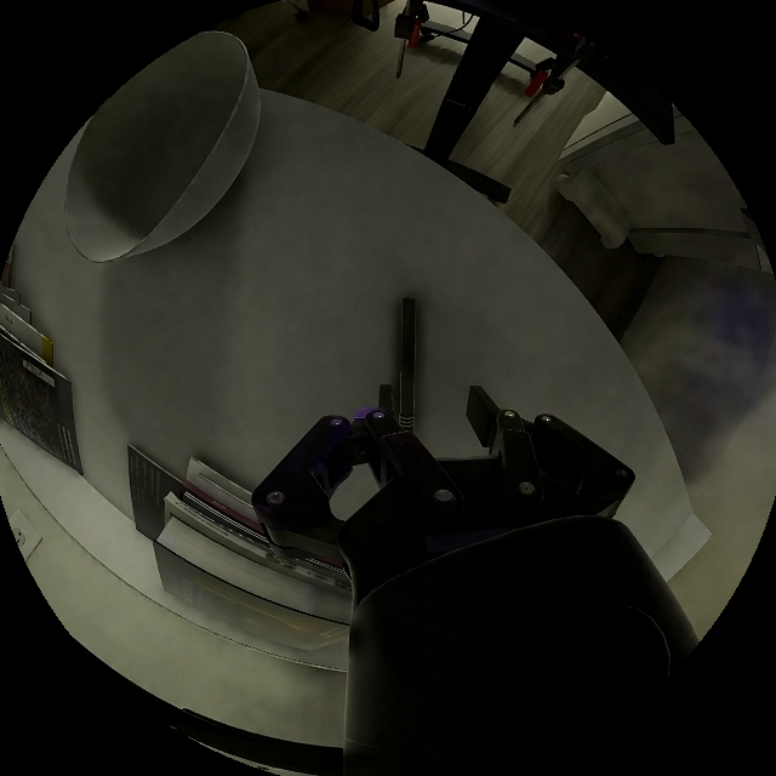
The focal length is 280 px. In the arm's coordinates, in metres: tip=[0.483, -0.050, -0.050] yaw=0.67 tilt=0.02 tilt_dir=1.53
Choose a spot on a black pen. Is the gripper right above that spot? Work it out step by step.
Black pen: at (410, 337)
Spot straight below the gripper: (421, 378)
Offset right in the picture ≈ -0.010 m
Offset up in the picture ≈ 0.032 m
Picture right, in the arm's axes = (cos(yaw), sin(yaw)) = (cos(0.67), sin(0.67)) = (0.784, 0.621)
Picture up, in the arm's axes = (-sin(yaw), cos(yaw)) = (-0.621, 0.784)
Move = offset right × picture right + offset up × picture up = -0.010 × (0.784, 0.621) + 0.032 × (-0.621, 0.784) = (-0.028, 0.019) m
New position = tip + move = (0.483, -0.050) + (-0.028, 0.019) = (0.455, -0.031) m
Length of the move = √((-0.028)² + 0.019²) = 0.034 m
Lined up (within 0.02 m)? 0.034 ≥ 0.02, so no
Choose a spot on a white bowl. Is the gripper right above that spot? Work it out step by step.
White bowl: at (161, 194)
Spot straight below the gripper: (421, 378)
Offset right in the picture ≈ -0.206 m
Offset up in the picture ≈ 0.159 m
Picture right, in the arm's axes = (cos(yaw), sin(yaw)) = (cos(0.67), sin(0.67)) = (0.784, 0.621)
Picture up, in the arm's axes = (-sin(yaw), cos(yaw)) = (-0.621, 0.784)
Move = offset right × picture right + offset up × picture up = -0.206 × (0.784, 0.621) + 0.159 × (-0.621, 0.784) = (-0.260, -0.003) m
New position = tip + move = (0.483, -0.050) + (-0.260, -0.003) = (0.223, -0.053) m
Length of the move = √((-0.260)² + (-0.003)²) = 0.260 m
Lined up (within 0.02 m)? 0.260 ≥ 0.02, so no
